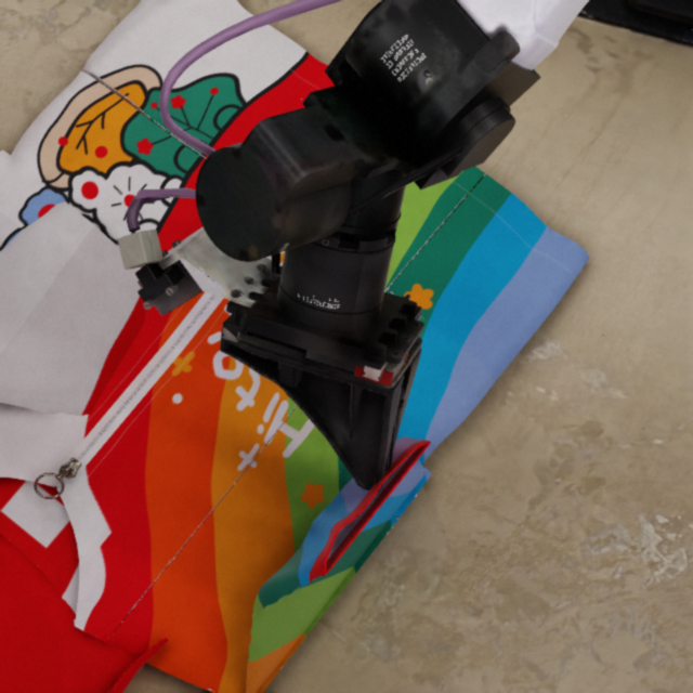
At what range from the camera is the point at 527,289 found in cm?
108.1

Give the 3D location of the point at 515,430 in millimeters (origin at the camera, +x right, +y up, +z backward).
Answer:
(114, -57, -1077)

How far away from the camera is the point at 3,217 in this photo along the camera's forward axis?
1.104 m

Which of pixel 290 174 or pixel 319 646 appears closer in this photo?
pixel 290 174

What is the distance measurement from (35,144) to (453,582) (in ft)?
1.366

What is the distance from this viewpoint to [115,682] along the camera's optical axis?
1.013 m

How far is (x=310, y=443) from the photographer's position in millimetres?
1052

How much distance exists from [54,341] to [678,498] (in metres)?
0.430

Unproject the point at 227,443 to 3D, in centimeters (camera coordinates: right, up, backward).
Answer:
(-7.8, -6.4, -105.1)

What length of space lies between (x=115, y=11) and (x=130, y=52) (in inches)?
2.15

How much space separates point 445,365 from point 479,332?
32 mm

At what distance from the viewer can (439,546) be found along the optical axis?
105.8 centimetres

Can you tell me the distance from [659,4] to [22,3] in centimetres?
46.1

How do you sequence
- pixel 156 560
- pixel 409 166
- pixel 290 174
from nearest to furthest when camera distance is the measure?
pixel 290 174 → pixel 409 166 → pixel 156 560

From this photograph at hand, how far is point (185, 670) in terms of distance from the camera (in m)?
1.020

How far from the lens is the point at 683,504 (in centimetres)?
106.2

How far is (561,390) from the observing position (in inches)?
42.67

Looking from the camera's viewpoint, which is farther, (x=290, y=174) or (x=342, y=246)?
(x=342, y=246)

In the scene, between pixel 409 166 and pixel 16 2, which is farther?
pixel 16 2

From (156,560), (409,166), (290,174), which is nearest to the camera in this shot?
(290,174)

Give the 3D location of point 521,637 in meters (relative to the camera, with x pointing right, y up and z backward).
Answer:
(0.114, -0.190, -1.041)

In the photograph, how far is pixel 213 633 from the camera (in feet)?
3.359

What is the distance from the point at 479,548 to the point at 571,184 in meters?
0.265
